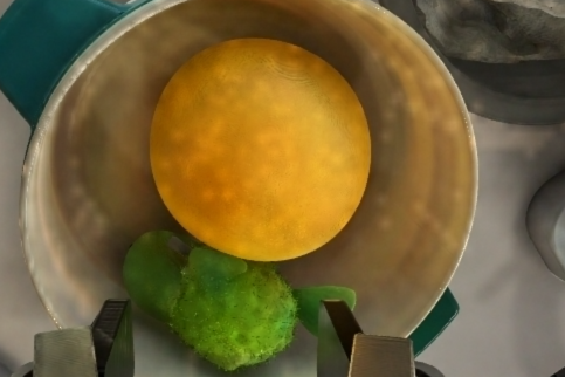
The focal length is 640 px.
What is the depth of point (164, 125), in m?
0.17
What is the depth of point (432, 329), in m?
0.20
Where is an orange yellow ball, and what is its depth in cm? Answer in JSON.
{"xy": [287, 155], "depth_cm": 15.9}
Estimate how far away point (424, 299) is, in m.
0.19
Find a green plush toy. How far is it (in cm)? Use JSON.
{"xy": [243, 322], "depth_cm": 18.0}
